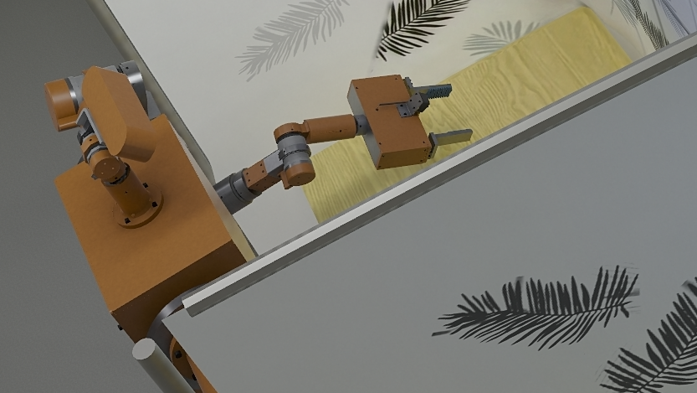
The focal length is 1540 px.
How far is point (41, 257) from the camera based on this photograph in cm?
395.3

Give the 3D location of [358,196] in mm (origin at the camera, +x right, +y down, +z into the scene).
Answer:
(17, 0, 2672)

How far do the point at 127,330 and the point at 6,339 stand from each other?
80.21 inches

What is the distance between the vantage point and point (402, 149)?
8.017ft

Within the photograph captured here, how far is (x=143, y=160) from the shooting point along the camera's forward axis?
179.4 centimetres

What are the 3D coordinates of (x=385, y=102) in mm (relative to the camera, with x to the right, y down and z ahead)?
(60, -153, 2499)

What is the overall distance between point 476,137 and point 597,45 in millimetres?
273

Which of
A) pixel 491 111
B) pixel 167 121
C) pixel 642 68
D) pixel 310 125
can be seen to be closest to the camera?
pixel 642 68

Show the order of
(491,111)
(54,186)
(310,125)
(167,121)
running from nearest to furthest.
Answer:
(167,121) → (310,125) → (491,111) → (54,186)

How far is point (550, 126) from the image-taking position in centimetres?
144.9

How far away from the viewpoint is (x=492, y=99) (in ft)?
8.874

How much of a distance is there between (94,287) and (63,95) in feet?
5.474

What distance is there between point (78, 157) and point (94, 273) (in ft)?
7.555

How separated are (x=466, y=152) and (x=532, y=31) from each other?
4.482 ft

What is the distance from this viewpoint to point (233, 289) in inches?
57.39

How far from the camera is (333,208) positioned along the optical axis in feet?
8.779

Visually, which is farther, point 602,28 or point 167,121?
point 602,28

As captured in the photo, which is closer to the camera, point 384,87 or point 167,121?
point 167,121

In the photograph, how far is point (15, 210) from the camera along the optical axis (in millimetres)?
4100

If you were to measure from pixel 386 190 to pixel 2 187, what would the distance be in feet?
9.491

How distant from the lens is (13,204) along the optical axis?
411.7cm

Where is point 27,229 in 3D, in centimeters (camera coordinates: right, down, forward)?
(-84.5, 8.6, 403.9)
